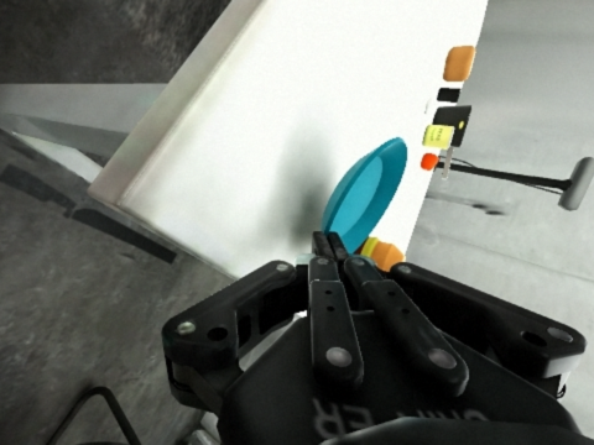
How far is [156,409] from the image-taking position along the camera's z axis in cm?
123.6

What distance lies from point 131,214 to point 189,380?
5.4cm

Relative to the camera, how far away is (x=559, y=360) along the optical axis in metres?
0.081

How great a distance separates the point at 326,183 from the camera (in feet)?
0.702

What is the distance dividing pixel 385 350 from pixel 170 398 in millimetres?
1613

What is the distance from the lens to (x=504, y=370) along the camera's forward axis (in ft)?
0.256

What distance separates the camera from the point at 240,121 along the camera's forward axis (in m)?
0.115

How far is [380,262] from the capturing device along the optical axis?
253 mm

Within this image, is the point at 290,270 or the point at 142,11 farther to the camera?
the point at 142,11

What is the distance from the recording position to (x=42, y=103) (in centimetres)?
26.9

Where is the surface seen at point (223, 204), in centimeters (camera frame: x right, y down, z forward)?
(-3.3, -0.8, 11.9)

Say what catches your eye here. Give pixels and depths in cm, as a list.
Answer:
- toy loaf (459,59): 58.0 cm
- green can (443,136): 59.5 cm
- black toy pot (462,111): 65.3 cm
- blue dish (352,218): 21.1 cm

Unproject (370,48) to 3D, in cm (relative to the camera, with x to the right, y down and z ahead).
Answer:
(5.7, -13.7, 22.2)

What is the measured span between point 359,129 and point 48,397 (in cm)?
118.9

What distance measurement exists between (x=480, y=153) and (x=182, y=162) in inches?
80.95

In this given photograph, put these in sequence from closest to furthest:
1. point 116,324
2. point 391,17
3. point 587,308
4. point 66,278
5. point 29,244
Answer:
point 391,17 → point 29,244 → point 66,278 → point 116,324 → point 587,308

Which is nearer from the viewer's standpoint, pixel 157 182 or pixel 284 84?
pixel 157 182

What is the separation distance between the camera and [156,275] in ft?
3.434
